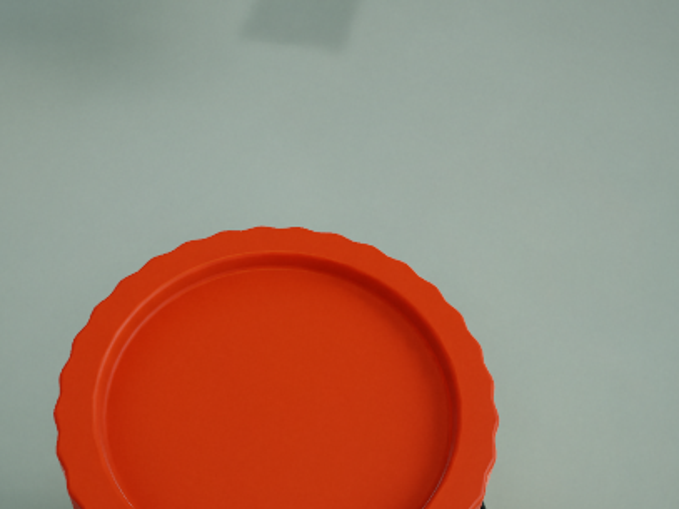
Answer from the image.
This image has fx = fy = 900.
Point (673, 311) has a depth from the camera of 0.201 meters.
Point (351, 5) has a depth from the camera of 0.246 meters.
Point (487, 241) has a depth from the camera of 0.210 meters.
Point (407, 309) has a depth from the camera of 0.115 meters.
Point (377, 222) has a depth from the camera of 0.212 meters.
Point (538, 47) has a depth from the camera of 0.238 meters.
